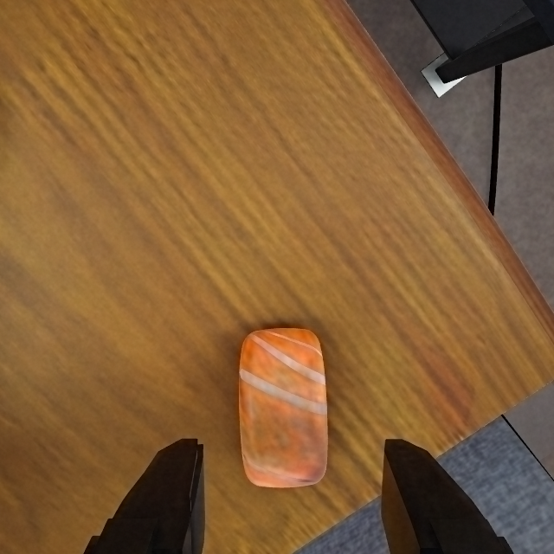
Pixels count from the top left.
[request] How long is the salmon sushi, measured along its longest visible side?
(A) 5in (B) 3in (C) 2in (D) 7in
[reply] (C) 2in
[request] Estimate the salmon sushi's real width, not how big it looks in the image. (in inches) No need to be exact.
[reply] 1in
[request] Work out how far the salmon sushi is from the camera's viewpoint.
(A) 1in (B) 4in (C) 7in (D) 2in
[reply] (C) 7in
